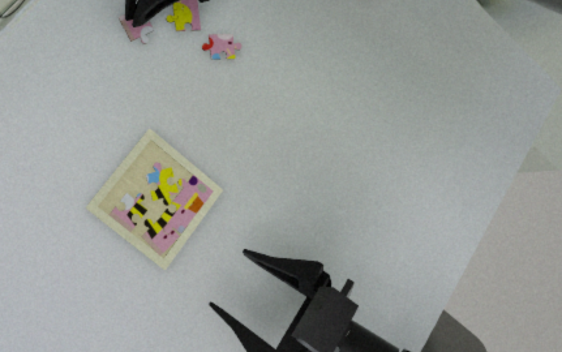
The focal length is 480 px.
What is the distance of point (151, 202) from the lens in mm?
493

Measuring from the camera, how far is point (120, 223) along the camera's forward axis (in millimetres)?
475

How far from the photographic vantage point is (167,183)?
0.50 metres

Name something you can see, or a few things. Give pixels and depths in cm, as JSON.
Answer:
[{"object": "wooden puzzle board", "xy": [131, 175], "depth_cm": 48.4}]

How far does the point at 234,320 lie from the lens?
42.4 centimetres

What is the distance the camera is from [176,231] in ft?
1.65

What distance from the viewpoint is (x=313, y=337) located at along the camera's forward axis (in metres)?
0.34
